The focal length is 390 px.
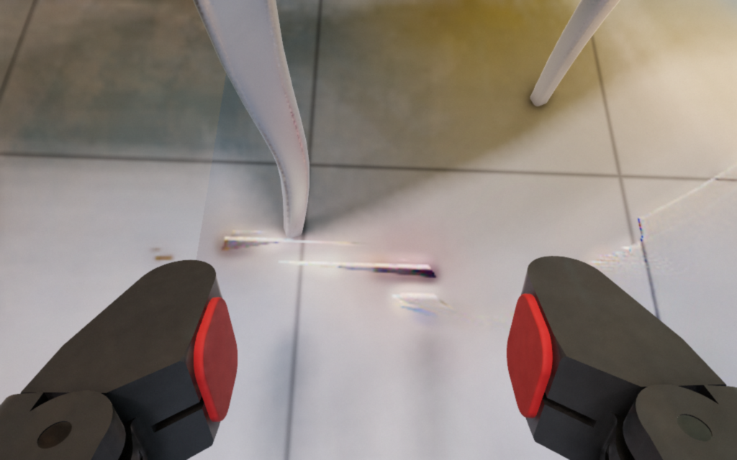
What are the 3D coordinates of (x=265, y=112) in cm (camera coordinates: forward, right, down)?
(23.1, -6.1, -7.0)

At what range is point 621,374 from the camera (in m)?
0.095

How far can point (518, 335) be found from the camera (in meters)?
0.129

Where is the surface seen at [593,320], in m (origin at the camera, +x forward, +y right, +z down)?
(0.110, 0.064, 0.026)

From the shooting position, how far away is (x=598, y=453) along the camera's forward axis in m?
0.107

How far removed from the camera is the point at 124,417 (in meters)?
0.097

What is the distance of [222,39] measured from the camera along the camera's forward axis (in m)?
0.173

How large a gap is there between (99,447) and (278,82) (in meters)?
0.180

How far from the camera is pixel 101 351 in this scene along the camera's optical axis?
4.03 inches

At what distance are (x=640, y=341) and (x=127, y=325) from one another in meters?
0.141

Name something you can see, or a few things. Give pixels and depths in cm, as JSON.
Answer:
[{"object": "chair", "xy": [262, 89], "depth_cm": 21.0}]

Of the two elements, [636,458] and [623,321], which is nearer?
[636,458]

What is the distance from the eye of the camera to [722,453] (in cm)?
7.7

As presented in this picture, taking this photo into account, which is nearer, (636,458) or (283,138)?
(636,458)

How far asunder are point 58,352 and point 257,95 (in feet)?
0.509

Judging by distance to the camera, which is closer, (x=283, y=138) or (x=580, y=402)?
(x=580, y=402)

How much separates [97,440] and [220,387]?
0.041 metres

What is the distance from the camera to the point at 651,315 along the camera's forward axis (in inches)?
4.41
